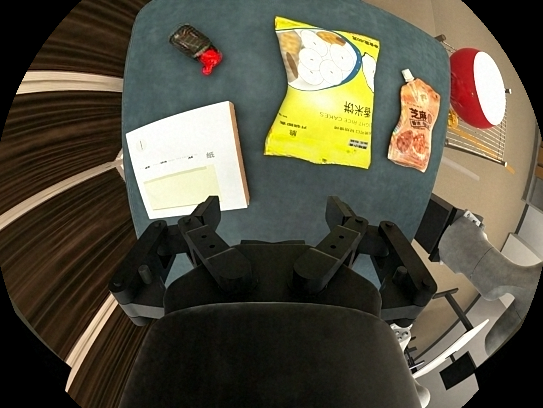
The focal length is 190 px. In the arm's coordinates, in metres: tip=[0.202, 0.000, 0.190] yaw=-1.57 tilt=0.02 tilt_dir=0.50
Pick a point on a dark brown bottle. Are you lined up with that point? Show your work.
Dark brown bottle: at (183, 40)
Where the gripper would land: (274, 160)
Error right in the image ≈ -0.142 m
Error up in the image ≈ 0.216 m
Image right, in the arm's axes = (cos(yaw), sin(yaw)) = (cos(-1.57), sin(-1.57)) = (0.001, -1.000)
Image up, in the arm's axes = (-sin(yaw), cos(yaw)) = (1.000, 0.001)
Move = error right × image right + error up × image up = -0.142 × (0.001, -1.000) + 0.216 × (1.000, 0.001) = (0.216, 0.142) m
Goal = tip + move = (0.202, 0.000) + (0.216, 0.142) = (0.418, 0.142) m
Distance to move = √(0.216² + 0.142²) = 0.258 m
Lined up (within 0.02 m)? 0.258 ≥ 0.02, so no
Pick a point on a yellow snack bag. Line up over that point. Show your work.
Yellow snack bag: at (330, 67)
Where the gripper would land: (274, 160)
Error right in the image ≈ 0.080 m
Error up in the image ≈ 0.155 m
Image right, in the arm's axes = (cos(yaw), sin(yaw)) = (cos(-1.57), sin(-1.57)) = (0.001, -1.000)
Image up, in the arm's axes = (-sin(yaw), cos(yaw)) = (1.000, 0.001)
Move = error right × image right + error up × image up = 0.080 × (0.001, -1.000) + 0.155 × (1.000, 0.001) = (0.155, -0.080) m
Goal = tip + move = (0.202, 0.000) + (0.155, -0.080) = (0.357, -0.080) m
Distance to move = √(0.155² + (-0.080)²) = 0.174 m
Lined up already (within 0.02 m)? 0.174 ≥ 0.02, so no
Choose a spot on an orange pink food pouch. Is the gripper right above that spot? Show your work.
Orange pink food pouch: at (420, 111)
Where the gripper would land: (274, 160)
Error right in the image ≈ 0.274 m
Error up in the image ≈ 0.119 m
Image right, in the arm's axes = (cos(yaw), sin(yaw)) = (cos(-1.57), sin(-1.57)) = (0.001, -1.000)
Image up, in the arm's axes = (-sin(yaw), cos(yaw)) = (1.000, 0.001)
Move = error right × image right + error up × image up = 0.274 × (0.001, -1.000) + 0.119 × (1.000, 0.001) = (0.119, -0.274) m
Goal = tip + move = (0.202, 0.000) + (0.119, -0.274) = (0.321, -0.274) m
Distance to move = √(0.119² + (-0.274)²) = 0.299 m
Lined up (within 0.02 m)? 0.299 ≥ 0.02, so no
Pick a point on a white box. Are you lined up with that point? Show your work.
White box: at (186, 170)
Where the gripper would land: (274, 160)
Error right in the image ≈ -0.146 m
Error up in the image ≈ -0.005 m
Image right, in the arm's axes = (cos(yaw), sin(yaw)) = (cos(-1.57), sin(-1.57)) = (0.001, -1.000)
Image up, in the arm's axes = (-sin(yaw), cos(yaw)) = (1.000, 0.001)
Move = error right × image right + error up × image up = -0.146 × (0.001, -1.000) + (-0.005) × (1.000, 0.001) = (-0.005, 0.146) m
Goal = tip + move = (0.202, 0.000) + (-0.005, 0.146) = (0.197, 0.146) m
Distance to move = √((-0.005)² + 0.146²) = 0.146 m
Lined up (within 0.02 m)? 0.146 ≥ 0.02, so no
